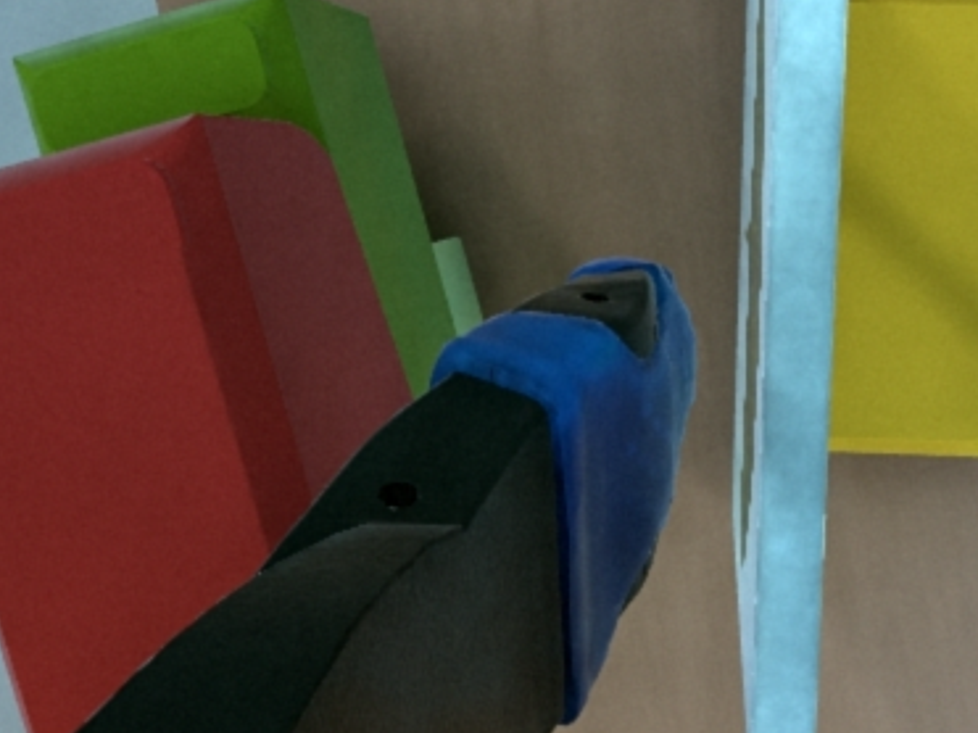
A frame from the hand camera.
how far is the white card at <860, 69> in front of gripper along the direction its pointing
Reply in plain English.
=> Along the gripper's pointing direction, the white card at <860, 69> lies ahead of the fingertips by 3.3in.
